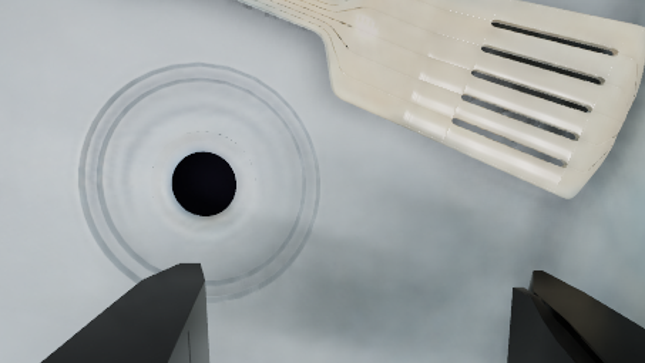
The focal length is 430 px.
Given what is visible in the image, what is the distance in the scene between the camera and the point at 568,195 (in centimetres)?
11.1

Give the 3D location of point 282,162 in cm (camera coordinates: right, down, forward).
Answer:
(-1.1, -0.5, 12.2)

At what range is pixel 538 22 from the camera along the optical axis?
0.106 meters

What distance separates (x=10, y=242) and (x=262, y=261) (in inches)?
2.71

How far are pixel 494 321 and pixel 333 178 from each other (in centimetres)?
6.6

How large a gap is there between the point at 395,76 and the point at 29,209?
10.4cm

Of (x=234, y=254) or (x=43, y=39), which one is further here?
(x=234, y=254)

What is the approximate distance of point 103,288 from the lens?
0.121 meters

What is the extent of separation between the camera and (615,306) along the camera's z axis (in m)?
0.105

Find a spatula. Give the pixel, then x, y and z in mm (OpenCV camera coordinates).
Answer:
(402,17), at (20, -41, 107)

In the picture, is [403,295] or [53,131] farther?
[403,295]

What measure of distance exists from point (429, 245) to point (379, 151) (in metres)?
0.032

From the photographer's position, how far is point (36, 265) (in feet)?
0.385

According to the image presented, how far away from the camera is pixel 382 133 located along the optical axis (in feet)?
0.388

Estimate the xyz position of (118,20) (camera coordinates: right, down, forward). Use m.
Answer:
(-0.051, -0.041, 0.104)

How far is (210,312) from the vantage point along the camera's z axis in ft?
0.413

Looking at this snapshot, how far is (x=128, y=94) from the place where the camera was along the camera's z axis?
0.364ft
